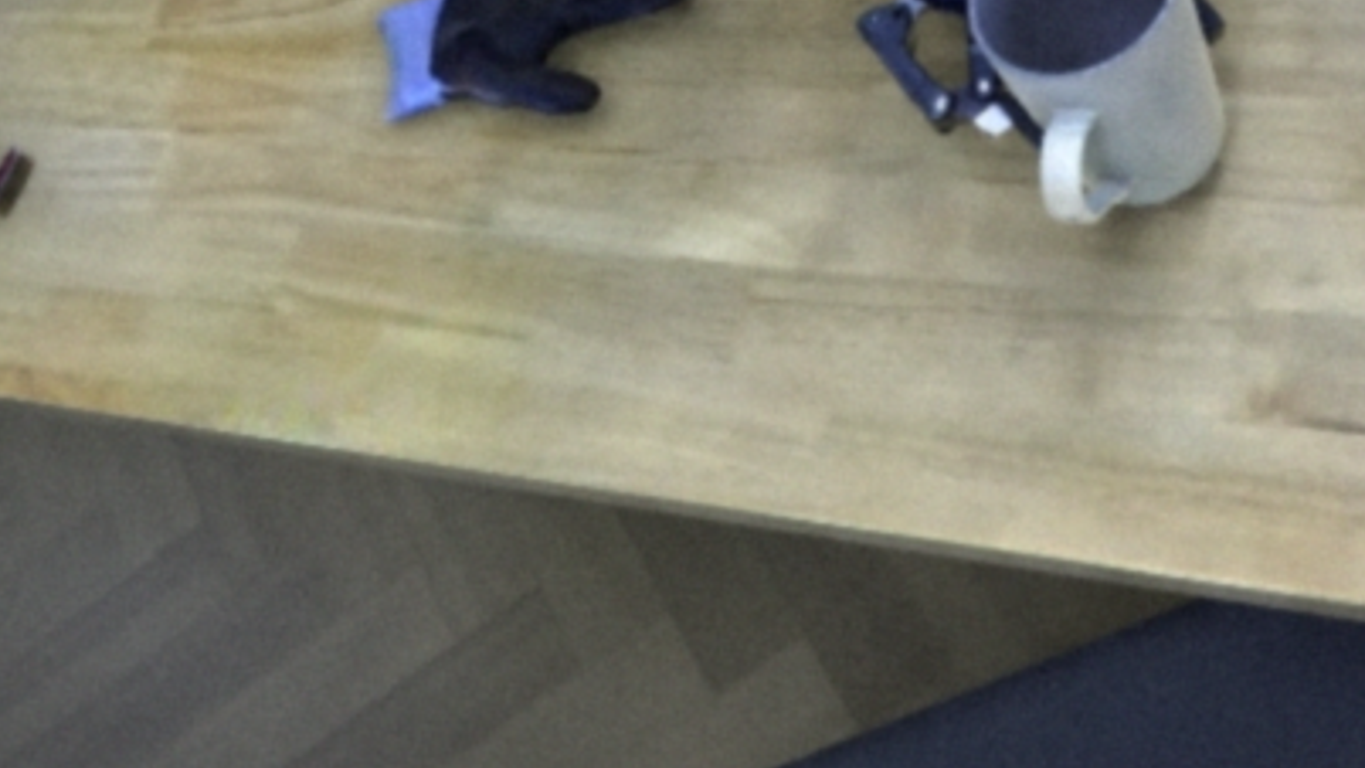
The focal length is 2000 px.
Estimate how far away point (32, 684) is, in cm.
196.5
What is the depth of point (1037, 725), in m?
1.07
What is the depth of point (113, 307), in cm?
113.8
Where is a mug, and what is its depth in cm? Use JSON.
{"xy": [1139, 83], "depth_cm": 78.2}
